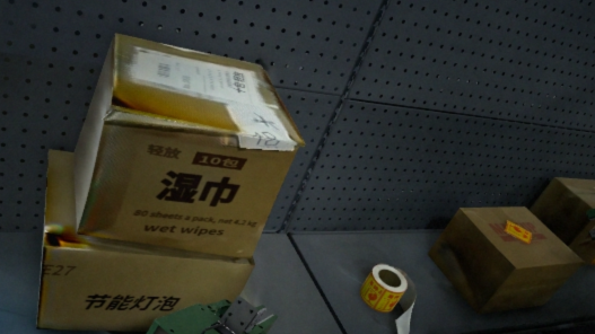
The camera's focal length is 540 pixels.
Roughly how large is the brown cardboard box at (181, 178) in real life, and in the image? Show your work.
Real span ≈ 24.8 cm
Edge pixels: (167, 246), (209, 54)
Span in the image = √((209 - 167)² + (246 - 54)²) = 197 px
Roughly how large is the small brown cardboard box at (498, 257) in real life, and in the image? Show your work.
Real span ≈ 27.3 cm
Edge pixels: (453, 215), (546, 302)
Span in the image = √((546 - 453)² + (302 - 215)²) = 127 px
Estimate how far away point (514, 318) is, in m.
1.055
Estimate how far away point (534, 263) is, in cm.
98.7
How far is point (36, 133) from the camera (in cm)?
73.2
